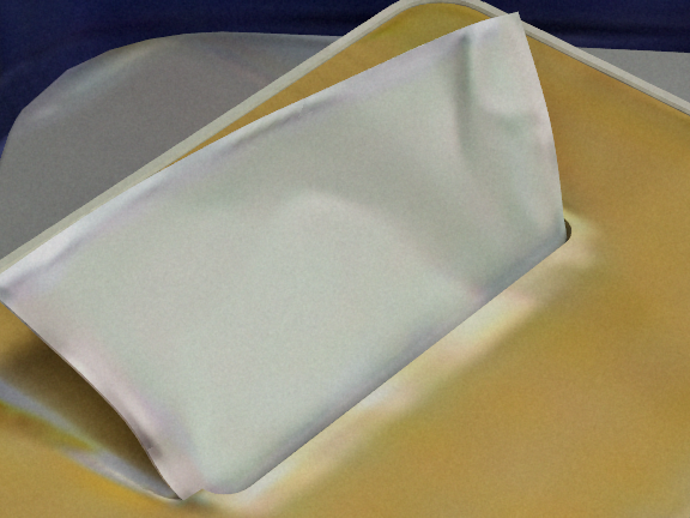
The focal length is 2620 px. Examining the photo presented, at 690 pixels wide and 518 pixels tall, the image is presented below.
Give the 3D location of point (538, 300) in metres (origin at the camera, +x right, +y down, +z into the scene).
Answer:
(0.030, 0.007, 0.413)

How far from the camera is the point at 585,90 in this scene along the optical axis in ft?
1.493

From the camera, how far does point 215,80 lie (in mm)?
564

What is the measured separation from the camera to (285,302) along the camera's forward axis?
15.37 inches

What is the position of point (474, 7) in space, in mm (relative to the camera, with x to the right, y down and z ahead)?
(23, -45, 474)

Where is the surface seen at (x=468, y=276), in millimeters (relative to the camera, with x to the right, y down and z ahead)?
(20, 3, 415)

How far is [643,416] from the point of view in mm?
393

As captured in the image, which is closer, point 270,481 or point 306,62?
point 270,481

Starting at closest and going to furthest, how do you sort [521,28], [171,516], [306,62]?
[171,516] < [521,28] < [306,62]

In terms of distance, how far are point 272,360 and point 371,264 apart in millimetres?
24

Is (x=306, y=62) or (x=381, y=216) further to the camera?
(x=306, y=62)

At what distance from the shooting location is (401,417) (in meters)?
0.392

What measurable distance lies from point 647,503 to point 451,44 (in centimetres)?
8.4

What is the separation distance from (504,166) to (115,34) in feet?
0.655

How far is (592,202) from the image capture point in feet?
1.416

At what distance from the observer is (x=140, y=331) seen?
38.0cm

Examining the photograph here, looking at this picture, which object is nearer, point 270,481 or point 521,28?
point 270,481

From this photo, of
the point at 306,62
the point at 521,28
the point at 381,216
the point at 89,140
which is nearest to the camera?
the point at 381,216

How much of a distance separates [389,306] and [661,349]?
0.139 ft

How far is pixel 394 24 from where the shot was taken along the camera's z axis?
470 millimetres

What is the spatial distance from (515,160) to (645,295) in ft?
0.100

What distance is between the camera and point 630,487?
0.381 meters
